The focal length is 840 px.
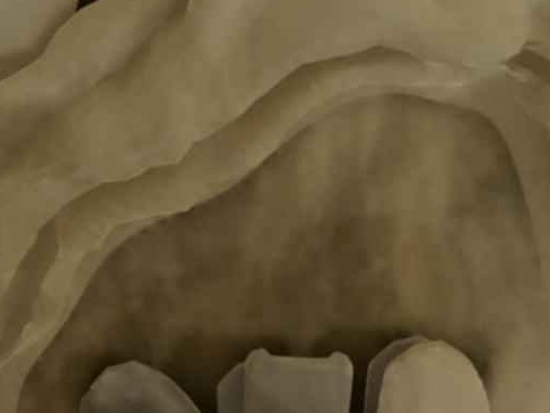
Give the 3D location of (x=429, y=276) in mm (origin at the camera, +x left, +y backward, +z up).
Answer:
(-19, -102, -9)

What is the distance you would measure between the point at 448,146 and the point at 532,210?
0.042ft

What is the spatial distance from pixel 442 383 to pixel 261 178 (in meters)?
0.032

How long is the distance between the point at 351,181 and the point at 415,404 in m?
0.028

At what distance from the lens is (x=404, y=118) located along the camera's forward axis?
0.289 feet

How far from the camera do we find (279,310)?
10.3cm

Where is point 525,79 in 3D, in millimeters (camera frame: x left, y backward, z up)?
(-24, -80, 12)

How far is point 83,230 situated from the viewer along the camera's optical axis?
8.5cm

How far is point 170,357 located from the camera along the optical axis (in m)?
0.107

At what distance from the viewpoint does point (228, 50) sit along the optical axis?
7.7cm

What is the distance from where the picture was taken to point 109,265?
0.098 m

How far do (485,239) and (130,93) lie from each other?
0.045m

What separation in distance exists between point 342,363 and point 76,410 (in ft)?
0.128

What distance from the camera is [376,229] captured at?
9.5 cm

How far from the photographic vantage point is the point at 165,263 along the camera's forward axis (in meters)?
0.098

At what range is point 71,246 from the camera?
0.088 m

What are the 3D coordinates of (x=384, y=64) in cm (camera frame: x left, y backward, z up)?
(-1.0, -7.6, 1.3)
